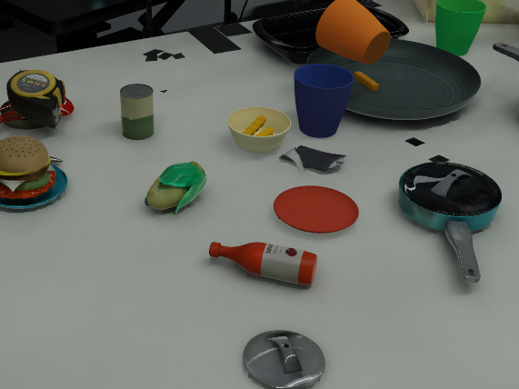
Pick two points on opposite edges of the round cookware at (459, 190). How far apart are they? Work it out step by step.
Actual size ≈ 11.0 cm
Edges: (401, 180), (501, 197)
Apparent size = √((501 − 401)² + (197 − 180)²) = 101 px
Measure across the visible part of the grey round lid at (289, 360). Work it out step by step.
Actual size ≈ 7.4 cm
Edges: (242, 360), (325, 360)
Apparent size = 325 − 242 = 83 px
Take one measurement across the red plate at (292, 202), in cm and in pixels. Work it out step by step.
Actual size ≈ 9.7 cm
Edges: (273, 209), (358, 209)
Apparent size = 358 − 273 = 85 px
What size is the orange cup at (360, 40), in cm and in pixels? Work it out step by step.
Actual size ≈ 10.0 cm
Edges: (324, 11), (380, 57)
Apparent size = √((380 − 324)² + (57 − 11)²) = 72 px
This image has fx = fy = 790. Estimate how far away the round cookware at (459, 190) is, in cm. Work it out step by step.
Distance = focal length × actual size ÷ apparent size = 790 × 11.0 ÷ 101 = 86.0 cm
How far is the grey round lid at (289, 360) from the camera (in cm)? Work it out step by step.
Distance = focal length × actual size ÷ apparent size = 790 × 7.4 ÷ 83 = 70.4 cm
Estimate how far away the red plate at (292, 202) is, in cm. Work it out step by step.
Distance = focal length × actual size ÷ apparent size = 790 × 9.7 ÷ 85 = 90.2 cm
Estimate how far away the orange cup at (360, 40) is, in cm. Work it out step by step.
Distance = focal length × actual size ÷ apparent size = 790 × 10.0 ÷ 72 = 109.7 cm
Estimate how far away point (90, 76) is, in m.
1.20
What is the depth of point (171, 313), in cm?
76.0
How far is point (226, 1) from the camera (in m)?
1.53
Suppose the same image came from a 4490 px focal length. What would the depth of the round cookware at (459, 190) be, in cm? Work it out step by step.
Distance = focal length × actual size ÷ apparent size = 4490 × 11.0 ÷ 101 = 489.0 cm
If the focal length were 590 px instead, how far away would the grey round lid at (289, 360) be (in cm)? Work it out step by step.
Distance = focal length × actual size ÷ apparent size = 590 × 7.4 ÷ 83 = 52.6 cm
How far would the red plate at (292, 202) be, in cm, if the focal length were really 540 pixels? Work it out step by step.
Distance = focal length × actual size ÷ apparent size = 540 × 9.7 ÷ 85 = 61.6 cm
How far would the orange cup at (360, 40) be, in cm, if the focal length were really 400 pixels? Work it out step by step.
Distance = focal length × actual size ÷ apparent size = 400 × 10.0 ÷ 72 = 55.6 cm
